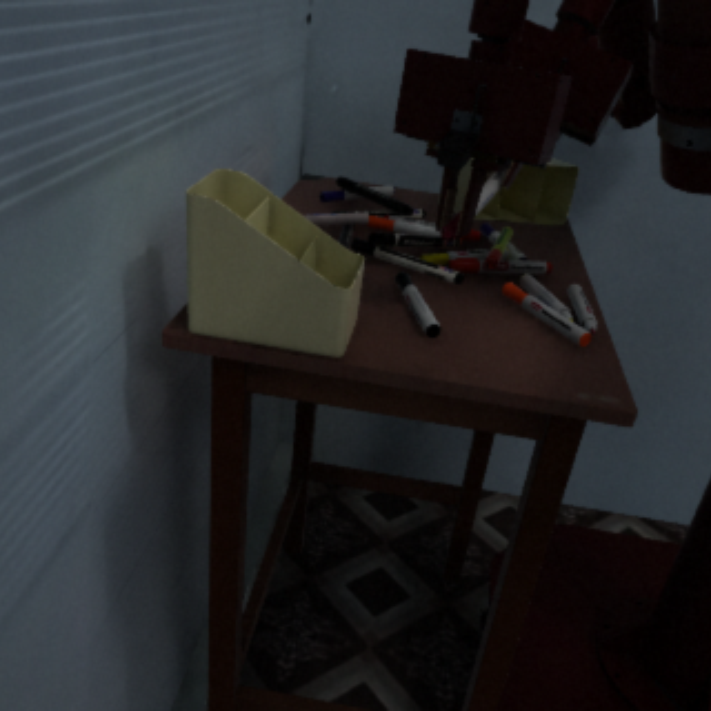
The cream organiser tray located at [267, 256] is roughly 6 inches across.
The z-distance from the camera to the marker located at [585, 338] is 28 inches.
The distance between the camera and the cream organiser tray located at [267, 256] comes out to 24 inches.
